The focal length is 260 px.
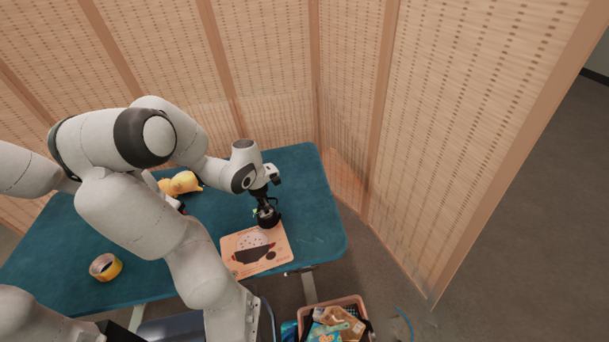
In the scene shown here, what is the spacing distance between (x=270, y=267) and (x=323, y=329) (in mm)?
436

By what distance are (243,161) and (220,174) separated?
78 millimetres

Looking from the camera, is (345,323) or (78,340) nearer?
(78,340)

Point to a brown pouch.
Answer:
(335, 316)

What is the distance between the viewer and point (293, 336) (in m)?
1.244

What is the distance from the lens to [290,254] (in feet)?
3.278

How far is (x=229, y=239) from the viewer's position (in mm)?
1077

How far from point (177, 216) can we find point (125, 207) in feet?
0.373

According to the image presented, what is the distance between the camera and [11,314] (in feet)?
1.879

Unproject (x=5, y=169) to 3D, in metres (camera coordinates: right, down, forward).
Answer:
(-0.630, -0.003, 0.558)

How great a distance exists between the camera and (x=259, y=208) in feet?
3.603

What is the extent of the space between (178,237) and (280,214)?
1.875ft

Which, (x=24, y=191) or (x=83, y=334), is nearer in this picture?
(x=24, y=191)

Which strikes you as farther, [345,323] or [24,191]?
[345,323]

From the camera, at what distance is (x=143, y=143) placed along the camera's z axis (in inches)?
16.02

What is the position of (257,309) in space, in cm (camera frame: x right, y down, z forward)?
(-15.2, 44.8, 85.1)

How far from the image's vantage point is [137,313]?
1.585m

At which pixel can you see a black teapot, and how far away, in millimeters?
(269,222), 1061 millimeters

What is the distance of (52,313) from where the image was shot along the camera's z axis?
2.412 feet
